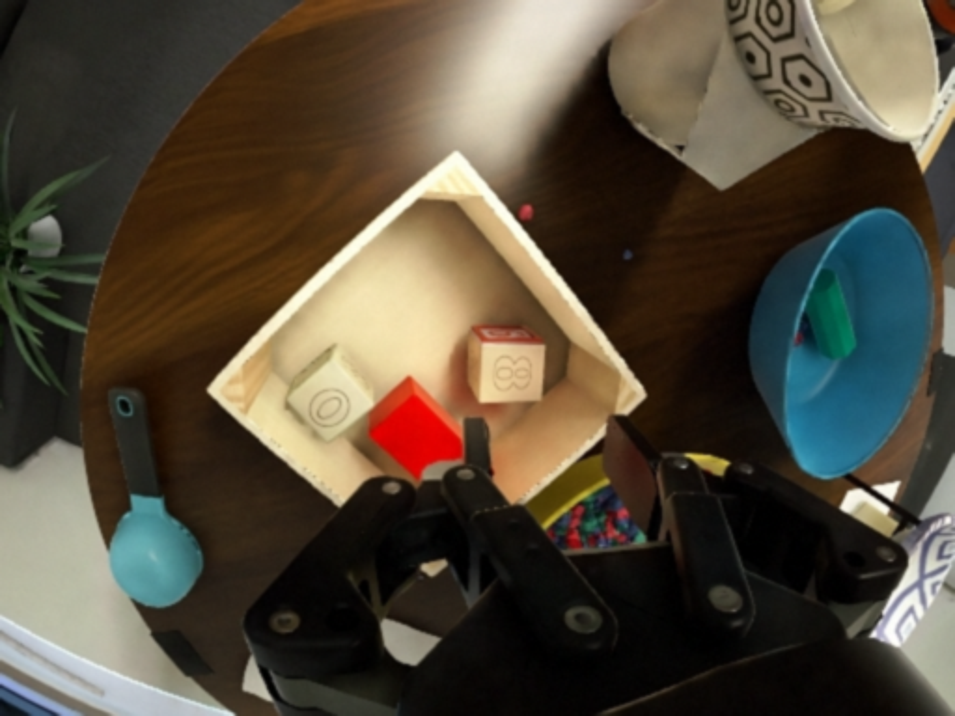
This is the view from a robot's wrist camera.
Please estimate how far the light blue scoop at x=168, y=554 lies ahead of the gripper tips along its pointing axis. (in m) 0.039 m
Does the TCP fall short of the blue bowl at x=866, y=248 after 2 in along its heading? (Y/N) Y
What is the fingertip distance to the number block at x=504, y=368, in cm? 5.9 cm
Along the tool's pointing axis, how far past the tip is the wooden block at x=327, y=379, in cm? 4.8 cm
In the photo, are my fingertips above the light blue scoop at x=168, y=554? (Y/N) Y
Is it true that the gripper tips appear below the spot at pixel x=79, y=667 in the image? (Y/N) N
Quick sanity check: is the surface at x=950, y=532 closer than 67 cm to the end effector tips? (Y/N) Y
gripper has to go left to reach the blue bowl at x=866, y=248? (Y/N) N
